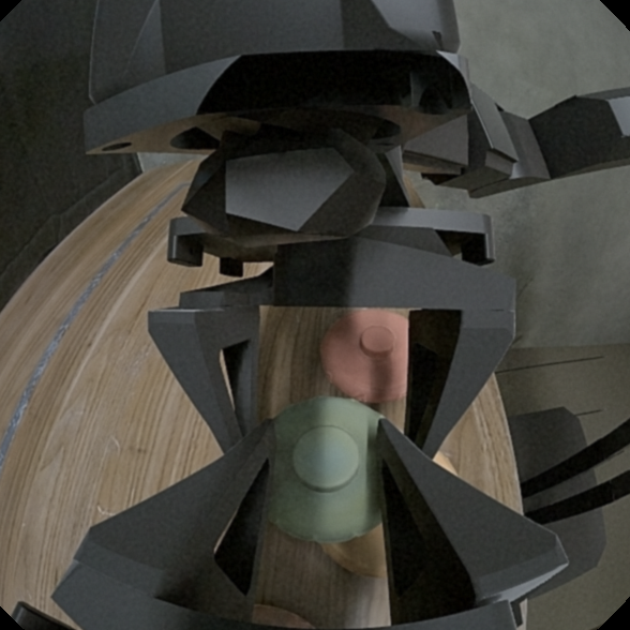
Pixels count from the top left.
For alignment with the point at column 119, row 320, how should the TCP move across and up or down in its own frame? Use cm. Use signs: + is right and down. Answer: [-23, 3]
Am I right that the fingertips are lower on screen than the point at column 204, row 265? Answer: yes
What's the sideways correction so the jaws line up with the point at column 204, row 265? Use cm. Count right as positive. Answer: -15
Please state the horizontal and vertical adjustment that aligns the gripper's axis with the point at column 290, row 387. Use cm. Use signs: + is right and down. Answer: [-3, 5]
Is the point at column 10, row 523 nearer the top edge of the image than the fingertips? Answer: no
